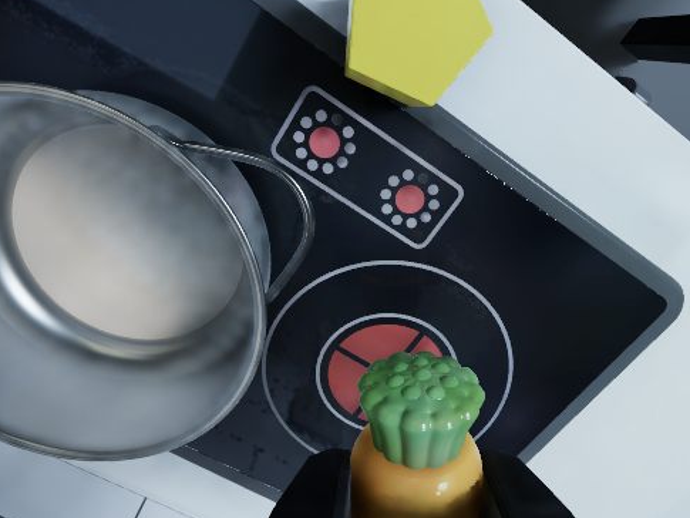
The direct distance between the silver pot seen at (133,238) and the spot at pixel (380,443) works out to 5 inches.
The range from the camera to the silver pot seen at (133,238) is 8 inches.
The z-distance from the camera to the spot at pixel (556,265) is 8 inches.
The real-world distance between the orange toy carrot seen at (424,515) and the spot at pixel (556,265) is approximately 5 inches.
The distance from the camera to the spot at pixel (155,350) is 9 inches.
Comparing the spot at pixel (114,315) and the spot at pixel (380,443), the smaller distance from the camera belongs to the spot at pixel (380,443).
